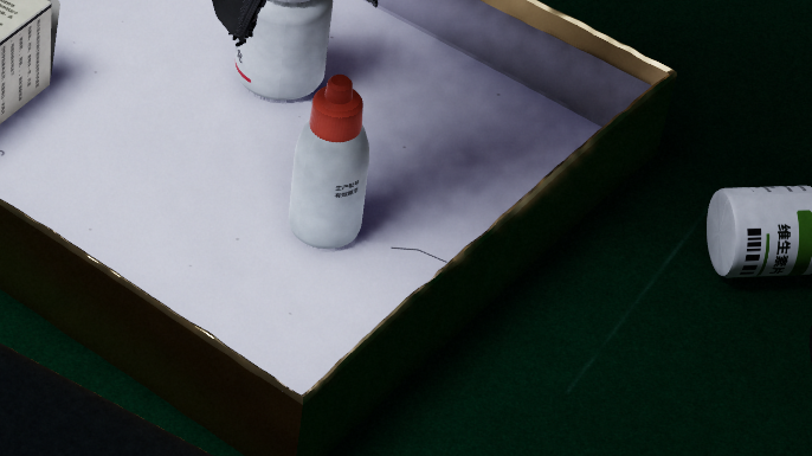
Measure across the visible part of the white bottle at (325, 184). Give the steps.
True size: about 2.7 cm
Endpoints: (292, 181), (365, 189)
Size in pixels = sqrt((365 - 292)^2 + (189 - 181)^2) = 73 px
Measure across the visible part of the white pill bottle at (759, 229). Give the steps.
True size: about 3.3 cm
Endpoints: (759, 187), (759, 277)
Size in pixels = 277 - 187 = 90 px
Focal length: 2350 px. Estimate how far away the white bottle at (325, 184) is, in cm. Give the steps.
Distance = focal length * true size / size in pixels = 2350 * 2.7 / 73 = 86.9 cm
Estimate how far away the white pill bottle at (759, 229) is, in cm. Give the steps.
Distance = focal length * true size / size in pixels = 2350 * 3.3 / 90 = 86.2 cm
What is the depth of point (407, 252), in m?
0.87
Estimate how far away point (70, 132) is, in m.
0.90
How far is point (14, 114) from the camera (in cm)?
90.4
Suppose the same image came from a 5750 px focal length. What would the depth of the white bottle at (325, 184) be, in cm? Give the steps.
Distance = focal length * true size / size in pixels = 5750 * 2.7 / 73 = 212.7 cm
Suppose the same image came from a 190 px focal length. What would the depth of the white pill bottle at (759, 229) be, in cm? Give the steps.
Distance = focal length * true size / size in pixels = 190 * 3.3 / 90 = 7.0 cm
